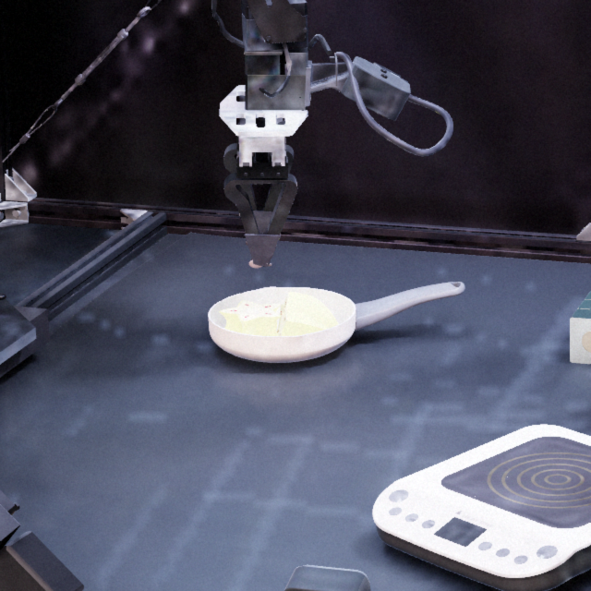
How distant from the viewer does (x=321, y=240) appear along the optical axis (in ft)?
7.051

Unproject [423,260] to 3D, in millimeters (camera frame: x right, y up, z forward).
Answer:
(111, 30, 2093)

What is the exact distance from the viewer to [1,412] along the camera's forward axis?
5.859ft

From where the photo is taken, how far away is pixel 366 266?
2.084 metres

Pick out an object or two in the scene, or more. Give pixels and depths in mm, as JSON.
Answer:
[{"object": "white pan", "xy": [357, 313], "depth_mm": 1886}]

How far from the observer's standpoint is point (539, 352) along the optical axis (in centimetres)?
186.4

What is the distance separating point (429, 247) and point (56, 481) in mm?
564

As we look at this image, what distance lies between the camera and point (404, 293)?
1900 millimetres

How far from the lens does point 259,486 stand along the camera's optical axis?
1.636 m

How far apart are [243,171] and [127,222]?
44.4cm

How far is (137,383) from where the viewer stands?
1.832 m

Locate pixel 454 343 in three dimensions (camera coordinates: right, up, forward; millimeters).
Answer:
(125, -38, 1889)

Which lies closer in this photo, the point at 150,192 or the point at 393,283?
the point at 393,283

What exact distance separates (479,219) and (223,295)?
25.4 cm

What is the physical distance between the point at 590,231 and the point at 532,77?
0.463ft

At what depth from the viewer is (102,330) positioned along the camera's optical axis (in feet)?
6.402

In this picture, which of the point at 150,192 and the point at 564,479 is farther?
the point at 150,192

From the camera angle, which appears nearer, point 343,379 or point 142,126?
point 343,379
